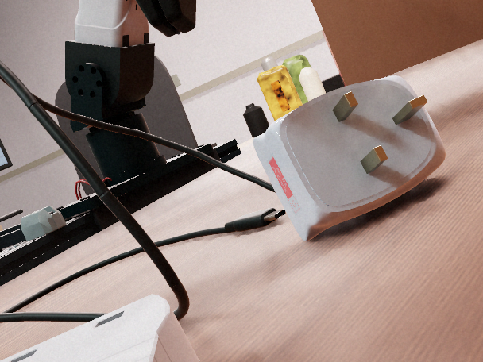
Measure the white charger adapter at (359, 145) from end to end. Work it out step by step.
Real size ≈ 6.8 cm
Opposite edges: (273, 187), (428, 113)
Size in pixels = sqrt((428 - 273)^2 + (187 - 113)^2) = 172 px
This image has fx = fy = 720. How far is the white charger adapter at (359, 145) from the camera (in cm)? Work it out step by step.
Distance = focal length * real size / size in pixels = 720 * 6.8 / 172 = 28.5 cm
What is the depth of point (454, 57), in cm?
96.7
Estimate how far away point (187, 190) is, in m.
0.704
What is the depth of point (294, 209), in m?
0.282
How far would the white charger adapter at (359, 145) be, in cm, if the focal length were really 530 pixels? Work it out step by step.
Distance = focal length * real size / size in pixels = 530 * 6.8 / 172 = 21.0 cm
